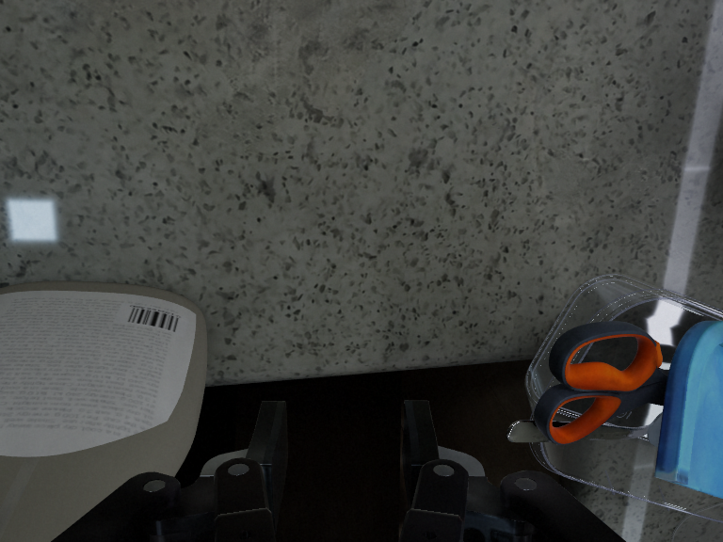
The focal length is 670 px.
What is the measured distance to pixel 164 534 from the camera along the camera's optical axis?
0.507 ft

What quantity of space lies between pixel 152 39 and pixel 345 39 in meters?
0.092

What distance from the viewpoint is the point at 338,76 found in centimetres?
33.8

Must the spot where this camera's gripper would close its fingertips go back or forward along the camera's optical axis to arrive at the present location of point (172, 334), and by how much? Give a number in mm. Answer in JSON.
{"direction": "forward", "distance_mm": 111}

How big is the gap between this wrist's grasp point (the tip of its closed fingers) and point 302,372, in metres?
0.196

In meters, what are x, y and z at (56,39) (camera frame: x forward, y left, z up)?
(0.313, 0.142, 0.108)

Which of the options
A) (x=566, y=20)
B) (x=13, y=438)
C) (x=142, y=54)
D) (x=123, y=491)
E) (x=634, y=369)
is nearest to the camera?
(x=123, y=491)

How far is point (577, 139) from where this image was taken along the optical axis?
36.9cm

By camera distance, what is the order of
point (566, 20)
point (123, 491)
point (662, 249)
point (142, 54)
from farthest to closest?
point (662, 249)
point (566, 20)
point (142, 54)
point (123, 491)

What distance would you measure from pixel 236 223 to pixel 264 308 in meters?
0.053

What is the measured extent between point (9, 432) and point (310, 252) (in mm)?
177

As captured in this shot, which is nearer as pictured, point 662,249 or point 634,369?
point 634,369

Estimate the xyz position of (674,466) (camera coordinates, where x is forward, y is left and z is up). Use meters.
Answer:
(0.356, -0.166, -0.104)

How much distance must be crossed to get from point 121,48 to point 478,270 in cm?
22.3

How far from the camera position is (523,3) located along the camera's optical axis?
33.6 cm

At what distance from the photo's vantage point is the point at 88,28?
31.3 centimetres

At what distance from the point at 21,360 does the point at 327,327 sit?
0.166 m

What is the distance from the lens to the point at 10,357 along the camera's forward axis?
0.281 metres

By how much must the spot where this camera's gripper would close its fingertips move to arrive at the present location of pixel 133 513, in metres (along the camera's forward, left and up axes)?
(-0.064, 0.045, -0.004)

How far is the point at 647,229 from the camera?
1.302ft

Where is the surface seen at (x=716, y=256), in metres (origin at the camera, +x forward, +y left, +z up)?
(0.411, -0.217, 0.009)

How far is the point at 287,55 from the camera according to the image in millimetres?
330

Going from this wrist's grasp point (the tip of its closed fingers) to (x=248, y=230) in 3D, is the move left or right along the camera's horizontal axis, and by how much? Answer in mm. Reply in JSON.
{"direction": "left", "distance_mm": 56}

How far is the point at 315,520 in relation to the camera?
1.564 meters

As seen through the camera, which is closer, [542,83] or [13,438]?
[13,438]

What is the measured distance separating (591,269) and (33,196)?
31.3 cm
